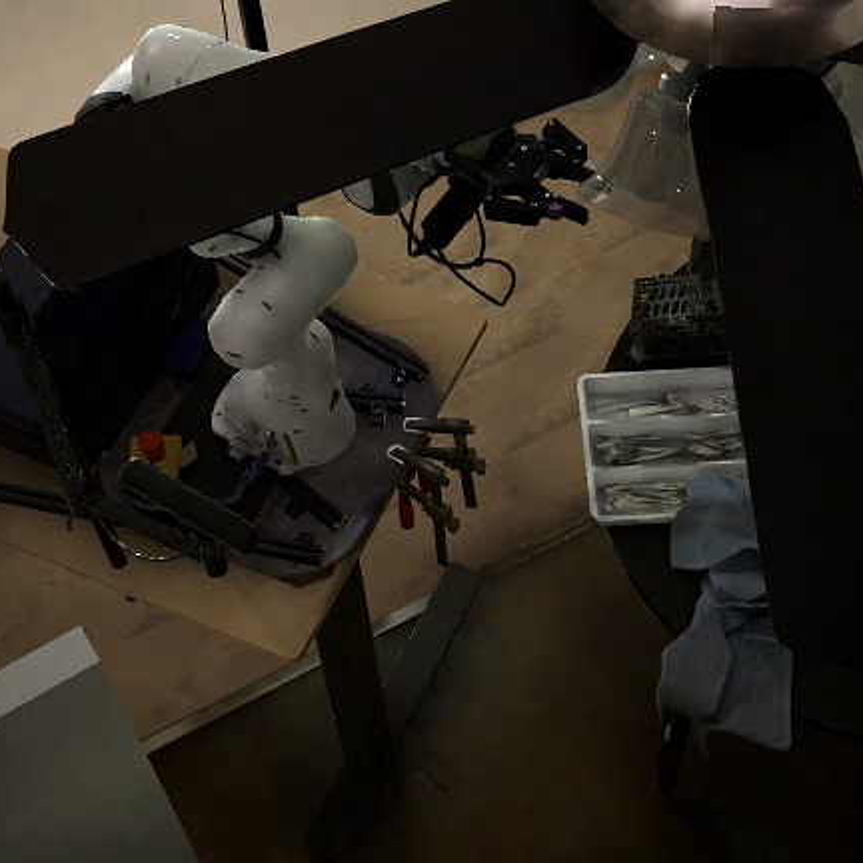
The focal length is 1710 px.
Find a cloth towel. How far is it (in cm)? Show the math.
Location: (718, 532)
Edge pixels: (722, 731), (729, 475)
Span in the image = sqrt((729 - 722)^2 + (731 - 475)^2) = 256 px
Real span: about 42.2 cm
Depth = focal length * real span / span in the image = 1710 * 42.2 / 256 = 281.9 cm
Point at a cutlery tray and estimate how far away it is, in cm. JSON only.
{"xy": [714, 384], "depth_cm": 291.1}
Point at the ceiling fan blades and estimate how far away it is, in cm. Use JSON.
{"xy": [834, 564], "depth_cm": 115.5}
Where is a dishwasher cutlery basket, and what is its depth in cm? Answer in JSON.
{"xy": [692, 306], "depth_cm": 284.9}
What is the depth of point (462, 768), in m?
3.350
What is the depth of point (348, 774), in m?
3.343
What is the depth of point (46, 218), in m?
1.395
